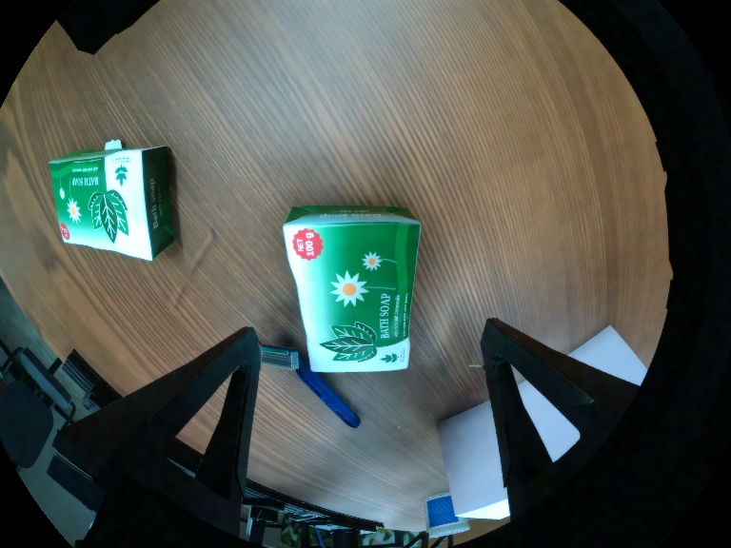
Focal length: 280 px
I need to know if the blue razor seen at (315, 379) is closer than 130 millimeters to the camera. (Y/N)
N
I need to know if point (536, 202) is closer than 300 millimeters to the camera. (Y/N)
Y
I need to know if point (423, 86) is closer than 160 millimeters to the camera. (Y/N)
Y
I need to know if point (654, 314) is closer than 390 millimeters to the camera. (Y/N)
Y
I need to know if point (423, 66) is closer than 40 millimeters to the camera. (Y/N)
N
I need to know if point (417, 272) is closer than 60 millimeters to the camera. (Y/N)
N
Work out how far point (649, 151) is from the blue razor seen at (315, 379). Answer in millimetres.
Roughly 284 millimeters
